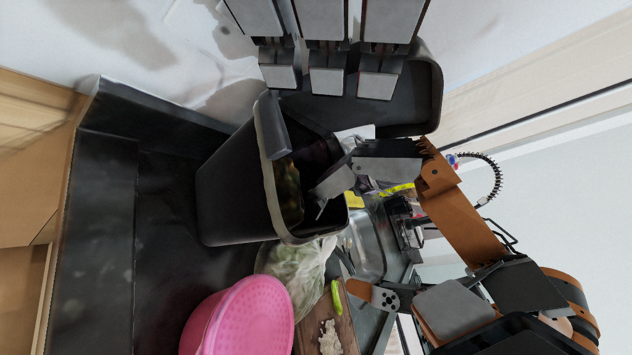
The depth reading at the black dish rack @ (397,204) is 1.375 metres.
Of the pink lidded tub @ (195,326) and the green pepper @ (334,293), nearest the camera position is the pink lidded tub.
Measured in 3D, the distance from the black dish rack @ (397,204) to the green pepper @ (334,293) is 1.040 metres.
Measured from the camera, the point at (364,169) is 0.196 metres away.
